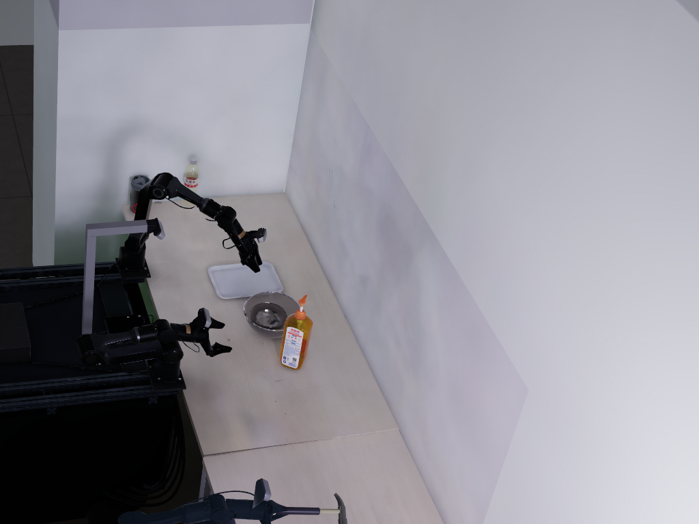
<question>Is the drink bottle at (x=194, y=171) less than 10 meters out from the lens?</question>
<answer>yes</answer>
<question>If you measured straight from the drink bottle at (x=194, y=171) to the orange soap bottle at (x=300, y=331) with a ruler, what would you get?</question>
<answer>1.00 meters</answer>
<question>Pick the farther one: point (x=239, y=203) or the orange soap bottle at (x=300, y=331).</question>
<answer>point (x=239, y=203)</answer>
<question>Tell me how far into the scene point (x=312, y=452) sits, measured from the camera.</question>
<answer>4.23 meters</answer>
